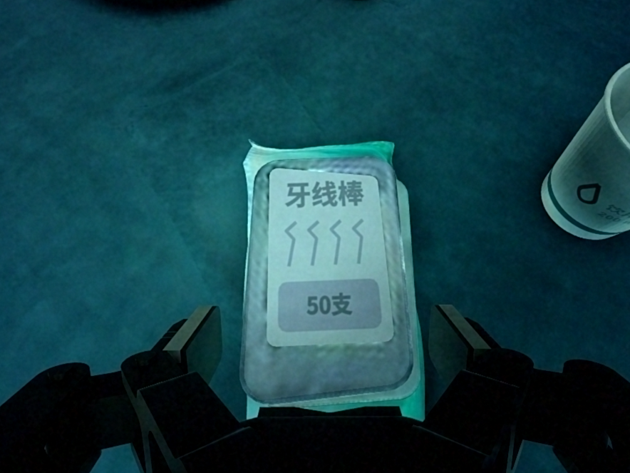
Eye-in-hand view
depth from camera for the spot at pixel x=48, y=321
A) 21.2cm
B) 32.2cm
A) 21.2cm
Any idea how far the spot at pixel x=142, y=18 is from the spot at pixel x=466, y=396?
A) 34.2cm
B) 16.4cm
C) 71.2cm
A) 34.2cm
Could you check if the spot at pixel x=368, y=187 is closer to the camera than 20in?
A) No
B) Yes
B) Yes
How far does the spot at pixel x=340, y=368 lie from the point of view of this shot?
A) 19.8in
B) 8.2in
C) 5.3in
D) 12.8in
C) 5.3in
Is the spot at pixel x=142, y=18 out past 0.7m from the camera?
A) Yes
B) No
B) No
